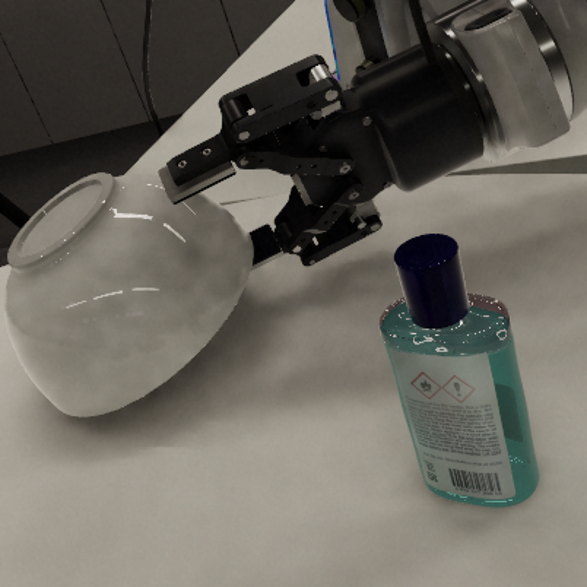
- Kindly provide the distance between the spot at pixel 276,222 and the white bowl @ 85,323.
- Around 5.4 in.
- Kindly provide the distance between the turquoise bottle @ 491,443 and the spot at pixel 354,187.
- Around 7.5 in.
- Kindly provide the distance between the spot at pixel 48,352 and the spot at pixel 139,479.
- Around 3.3 in.
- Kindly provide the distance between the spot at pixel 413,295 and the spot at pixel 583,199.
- Around 10.5 in.
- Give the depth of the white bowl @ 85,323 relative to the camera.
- Around 15.9 in.
